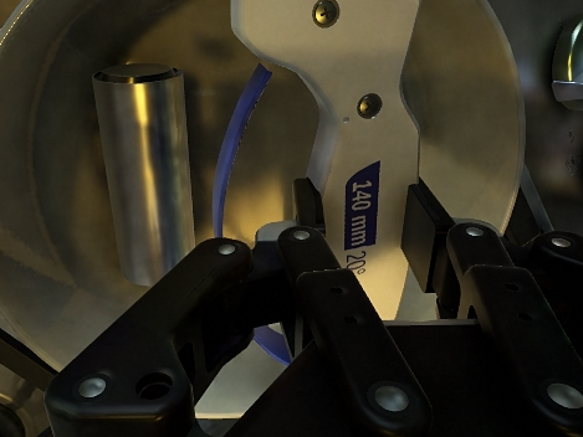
Tell me how far into the scene pixel (76, 104) sits, measured from the camera. I need it in millimeters. Answer in a sentence.

From the look of it, pixel (76, 104) is 186 mm from the camera.

Tell me how far into the scene the silver metal cylinder @ (143, 150) sits, measured from the camera. I need it in millimeters. Answer in a sentence.

From the look of it, the silver metal cylinder @ (143, 150) is 172 mm from the camera.

Tell me how far into the scene pixel (170, 293) sits, measured from the camera. I need it in millimeters. Answer in a sentence.

From the look of it, pixel (170, 293) is 105 mm from the camera.

Tell me how far into the scene pixel (96, 350) sits, measured from the camera. I need it in millimeters. Answer in a sentence.

From the look of it, pixel (96, 350) is 89 mm from the camera.

Tell me how far into the scene pixel (234, 224) sits, measured from the camera. I need it in millimeters. Answer in a sentence.

From the look of it, pixel (234, 224) is 229 mm from the camera.

Tell me how far into the scene pixel (277, 193) sits, measured from the camera. I need it in millimeters. Answer in a sentence.

From the look of it, pixel (277, 193) is 228 mm from the camera.

How far into the scene is pixel (517, 150), counting from the camera in millimeters? Answer in a sentence.

Relative to the camera, pixel (517, 150) sits at a depth of 177 mm.

What's the distance from my viewpoint to pixel (481, 71) in millimeters? Tell me briefly.

The z-distance from the camera to pixel (481, 71) is 174 mm.

